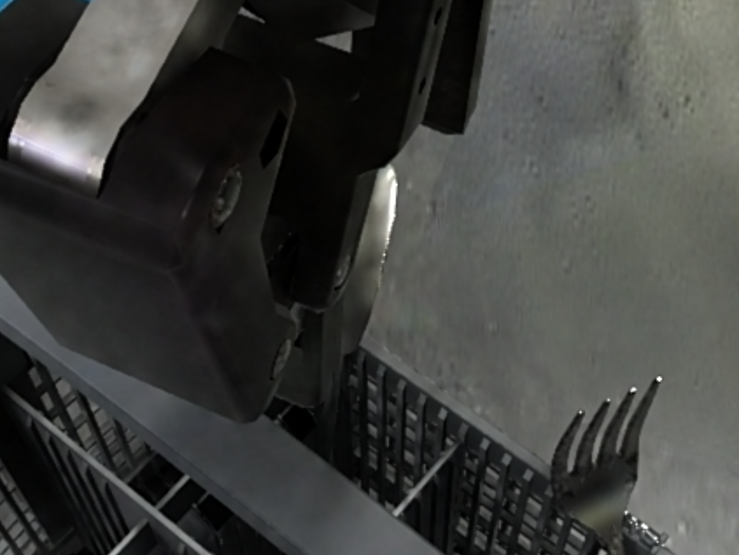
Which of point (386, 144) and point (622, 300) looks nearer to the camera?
point (386, 144)

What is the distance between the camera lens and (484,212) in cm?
55.5

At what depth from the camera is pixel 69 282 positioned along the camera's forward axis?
137mm

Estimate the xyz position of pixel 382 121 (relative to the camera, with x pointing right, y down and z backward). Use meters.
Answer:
(0.002, -0.018, -0.159)

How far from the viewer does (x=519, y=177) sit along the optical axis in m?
0.563

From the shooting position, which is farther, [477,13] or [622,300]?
[622,300]

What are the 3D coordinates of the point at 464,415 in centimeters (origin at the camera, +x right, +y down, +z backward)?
(2.5, 3.7, -37.5)

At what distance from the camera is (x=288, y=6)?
0.140 m

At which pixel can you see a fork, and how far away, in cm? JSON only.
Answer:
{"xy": [592, 503], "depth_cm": 35.1}

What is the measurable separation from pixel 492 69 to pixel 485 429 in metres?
0.255

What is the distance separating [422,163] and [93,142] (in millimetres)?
453

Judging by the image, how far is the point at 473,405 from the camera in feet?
1.675

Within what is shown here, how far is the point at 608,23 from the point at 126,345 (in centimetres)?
48.5

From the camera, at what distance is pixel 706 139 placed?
0.572 m

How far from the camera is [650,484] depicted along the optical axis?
1.618 feet

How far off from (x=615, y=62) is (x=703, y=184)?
0.070 metres

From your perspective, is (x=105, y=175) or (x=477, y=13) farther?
(x=477, y=13)

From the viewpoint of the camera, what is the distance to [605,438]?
13.09 inches
